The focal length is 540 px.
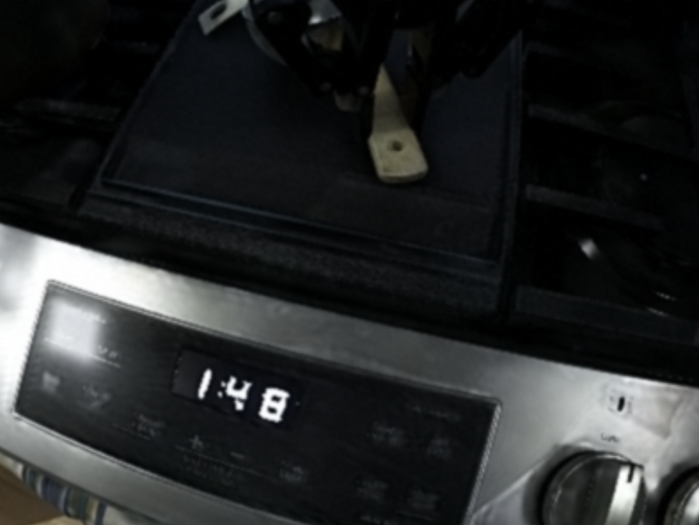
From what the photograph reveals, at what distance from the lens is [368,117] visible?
10.62 inches

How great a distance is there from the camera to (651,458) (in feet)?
0.799

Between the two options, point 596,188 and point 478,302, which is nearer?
point 478,302

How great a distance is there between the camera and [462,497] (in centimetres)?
24.6

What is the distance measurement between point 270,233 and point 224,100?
0.330ft

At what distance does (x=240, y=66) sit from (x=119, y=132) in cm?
8.7

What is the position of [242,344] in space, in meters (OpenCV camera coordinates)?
(-0.053, 0.042, 0.266)

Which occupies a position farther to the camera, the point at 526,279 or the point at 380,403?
the point at 526,279

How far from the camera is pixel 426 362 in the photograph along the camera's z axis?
260 millimetres

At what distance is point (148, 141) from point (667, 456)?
1.117ft

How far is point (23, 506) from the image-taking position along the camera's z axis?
3.317 feet

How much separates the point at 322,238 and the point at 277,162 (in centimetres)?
5.5

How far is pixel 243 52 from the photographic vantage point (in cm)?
33.0

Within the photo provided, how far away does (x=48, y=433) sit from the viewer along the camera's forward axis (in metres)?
0.259

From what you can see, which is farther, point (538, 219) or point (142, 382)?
point (538, 219)

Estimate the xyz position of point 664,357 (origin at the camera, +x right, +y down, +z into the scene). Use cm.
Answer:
(17.2, 5.3, 26.2)

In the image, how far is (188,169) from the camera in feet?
0.960
